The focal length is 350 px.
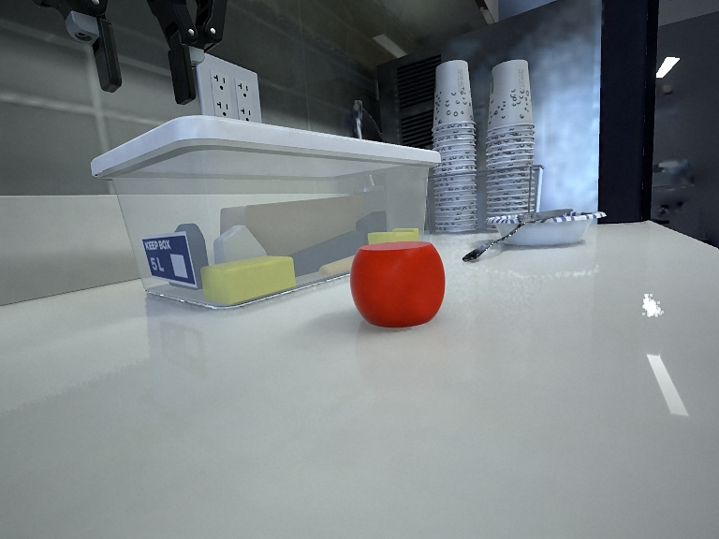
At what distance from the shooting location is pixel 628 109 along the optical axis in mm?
650

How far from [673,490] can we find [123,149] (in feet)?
1.125

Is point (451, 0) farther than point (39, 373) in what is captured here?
Yes

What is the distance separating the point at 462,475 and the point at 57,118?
0.511m

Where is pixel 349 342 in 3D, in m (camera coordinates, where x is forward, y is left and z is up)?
(0.179, 0.005, -0.037)

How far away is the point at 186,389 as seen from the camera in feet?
0.463

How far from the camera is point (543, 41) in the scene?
699mm

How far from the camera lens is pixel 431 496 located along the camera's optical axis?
0.081 meters

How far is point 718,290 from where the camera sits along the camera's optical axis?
0.715 ft

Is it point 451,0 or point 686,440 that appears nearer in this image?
point 686,440

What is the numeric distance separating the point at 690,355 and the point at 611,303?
0.074 metres

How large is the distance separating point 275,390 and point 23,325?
0.248 meters

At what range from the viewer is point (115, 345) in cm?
20.0

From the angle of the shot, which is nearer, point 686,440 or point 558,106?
point 686,440

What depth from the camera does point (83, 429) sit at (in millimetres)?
118

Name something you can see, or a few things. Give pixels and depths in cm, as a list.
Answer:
- nested paper cups [512, 93]: 64.8 cm
- bin lid [322, 139]: 28.4 cm
- clear plastic bin [188, 250]: 25.6 cm
- red rounded block [385, 297]: 18.6 cm

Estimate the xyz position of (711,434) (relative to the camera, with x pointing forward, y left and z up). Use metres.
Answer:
(0.094, -0.093, -0.044)

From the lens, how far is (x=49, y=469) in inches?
3.94
